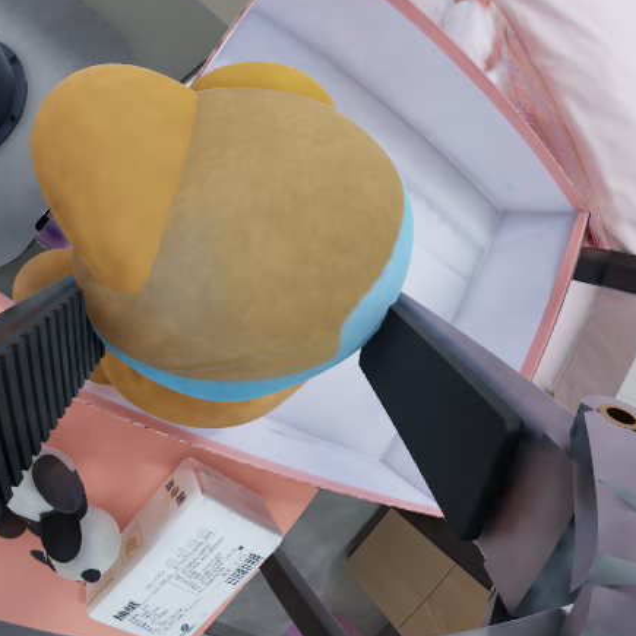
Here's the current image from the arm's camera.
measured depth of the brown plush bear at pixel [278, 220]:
2.8 inches
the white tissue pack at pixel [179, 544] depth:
9.7 inches
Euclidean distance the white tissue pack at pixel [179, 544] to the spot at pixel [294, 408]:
6.0 inches
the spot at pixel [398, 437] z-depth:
16.5 inches
